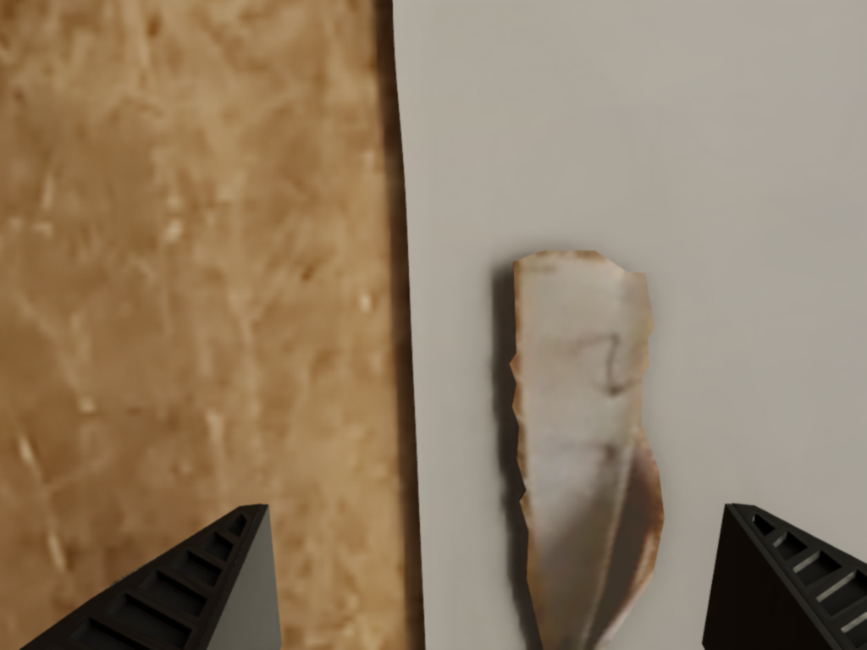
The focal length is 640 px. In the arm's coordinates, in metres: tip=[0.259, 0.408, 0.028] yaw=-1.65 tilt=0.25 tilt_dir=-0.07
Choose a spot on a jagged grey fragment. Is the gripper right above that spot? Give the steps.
Jagged grey fragment: at (568, 487)
Spot straight below the gripper: (472, 458)
Offset right in the picture ≈ 0.024 m
Offset up in the picture ≈ -0.006 m
Picture right, in the arm's axes = (cos(yaw), sin(yaw)) = (cos(-1.65), sin(-1.65)) = (-0.079, -0.997)
Picture up, in the arm's axes = (-sin(yaw), cos(yaw)) = (0.997, -0.079)
Move = offset right × picture right + offset up × picture up = 0.024 × (-0.079, -0.997) + (-0.006) × (0.997, -0.079) = (-0.008, -0.023) m
New position = tip + move = (0.259, 0.408) + (-0.008, -0.023) = (0.251, 0.385) m
Length of the move = √((-0.008)² + (-0.023)²) = 0.024 m
Lined up (within 0.02 m)? 0.024 ≥ 0.02, so no
